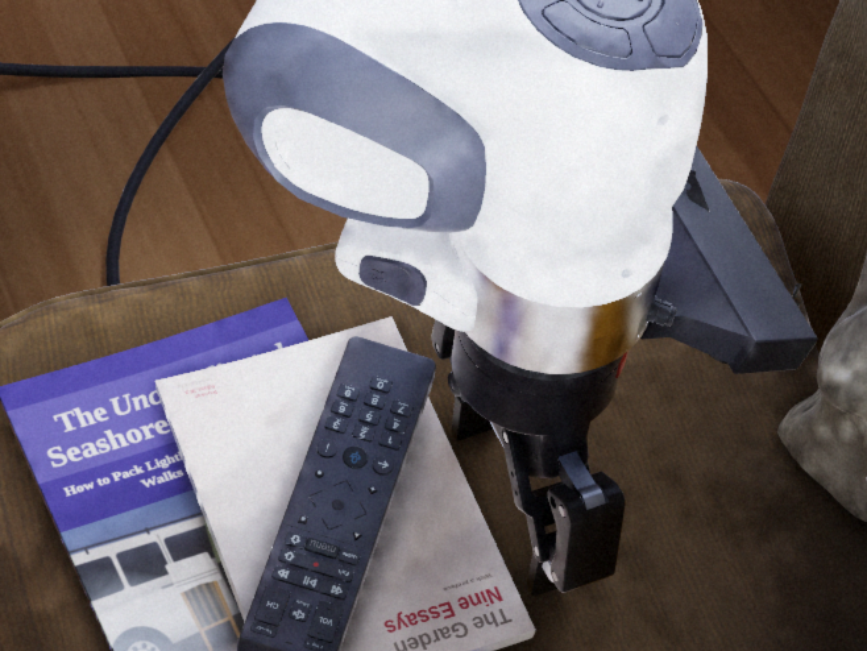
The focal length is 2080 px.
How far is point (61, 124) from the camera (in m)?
1.808
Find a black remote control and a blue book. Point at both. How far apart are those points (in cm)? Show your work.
Black remote control: at (297, 577), depth ≈ 93.9 cm
Blue book: at (140, 505), depth ≈ 98.2 cm
Difference across the image ≈ 8.4 cm
Depth difference = 98.2 − 93.9 = 4.3 cm
Straight-line distance = √(difference across the image² + depth difference²) = √(8.4² + 4.3²) = 9.4 cm
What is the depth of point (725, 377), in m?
1.067
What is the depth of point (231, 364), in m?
1.027
